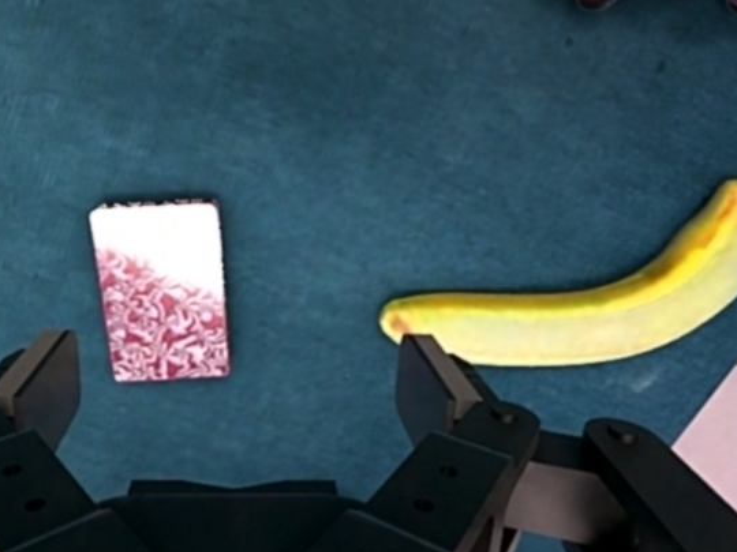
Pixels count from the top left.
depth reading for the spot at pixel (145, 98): 264 millimeters
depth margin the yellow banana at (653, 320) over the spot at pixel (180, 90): 45 millimeters
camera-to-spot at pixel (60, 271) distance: 279 millimeters
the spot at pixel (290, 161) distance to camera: 285 millimeters
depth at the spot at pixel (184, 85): 266 millimeters
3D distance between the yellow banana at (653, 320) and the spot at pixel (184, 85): 247 millimeters
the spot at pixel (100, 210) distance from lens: 259 millimeters
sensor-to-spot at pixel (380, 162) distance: 294 millimeters
